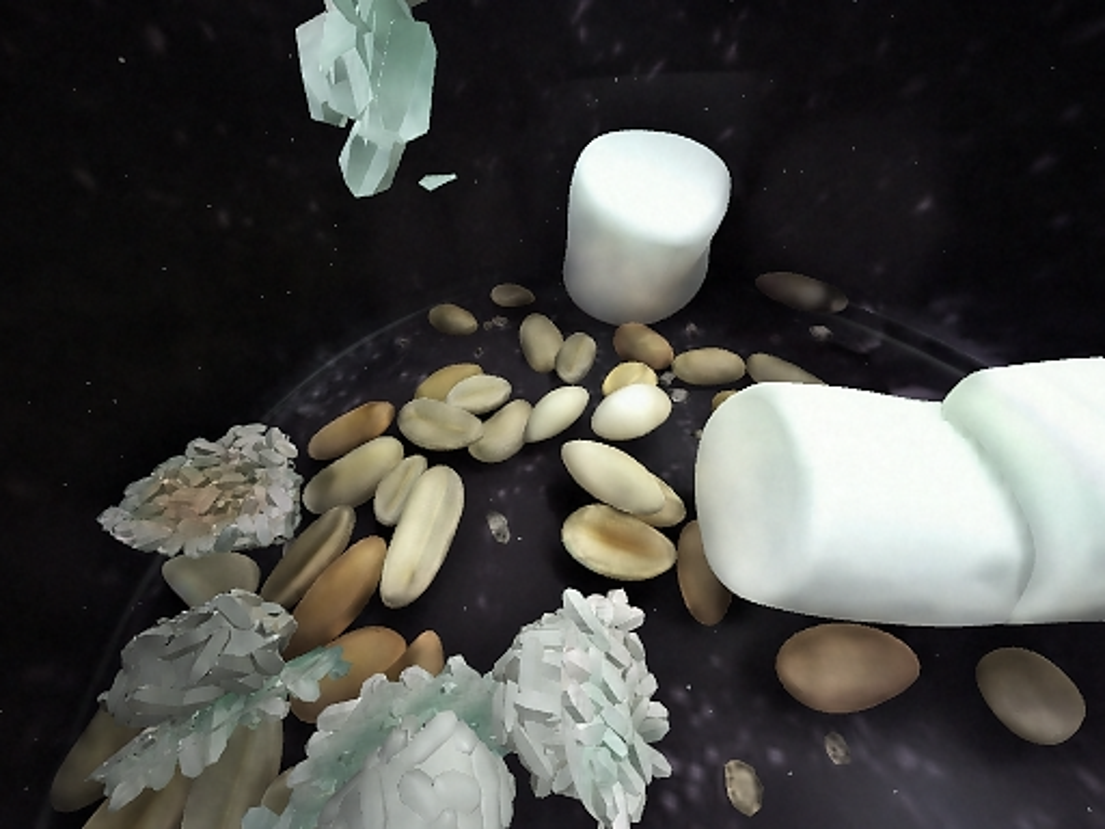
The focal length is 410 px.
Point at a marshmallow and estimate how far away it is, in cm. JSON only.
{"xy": [618, 242], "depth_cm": 7.3}
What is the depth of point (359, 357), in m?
0.091
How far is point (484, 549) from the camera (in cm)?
6.2
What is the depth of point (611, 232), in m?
0.072
